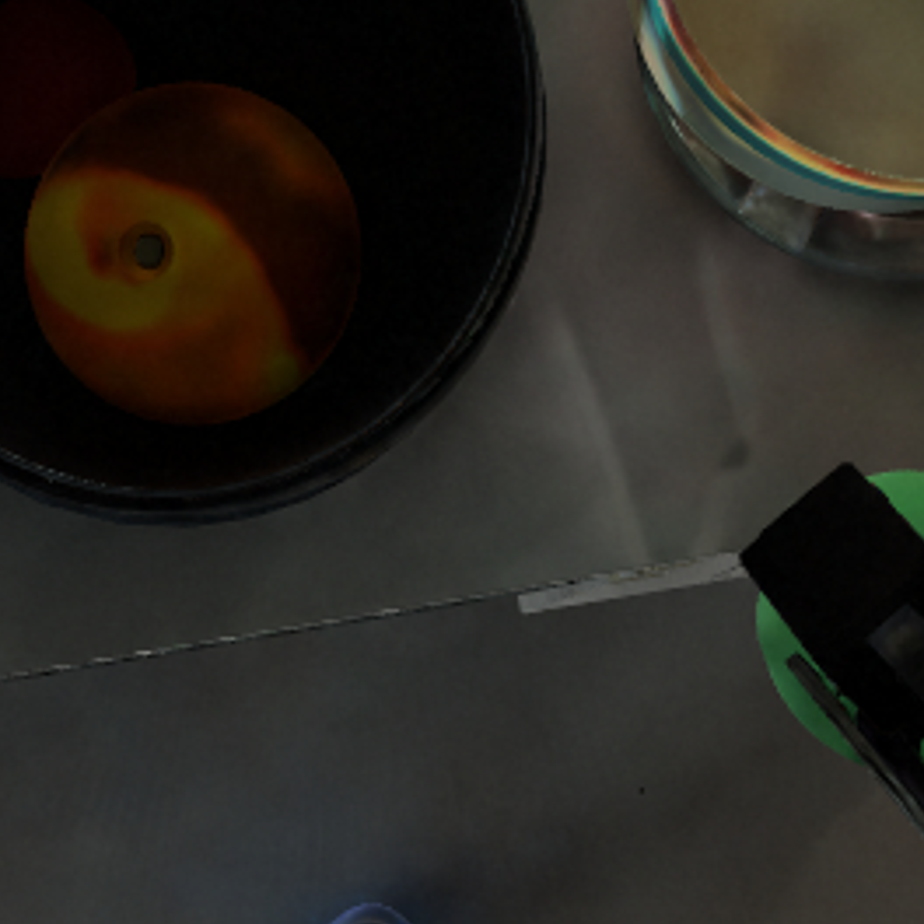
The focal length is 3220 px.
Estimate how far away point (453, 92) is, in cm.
74.8
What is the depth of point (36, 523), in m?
0.76
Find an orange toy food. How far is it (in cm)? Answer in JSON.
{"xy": [148, 253], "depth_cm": 70.7}
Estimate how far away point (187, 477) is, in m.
0.72
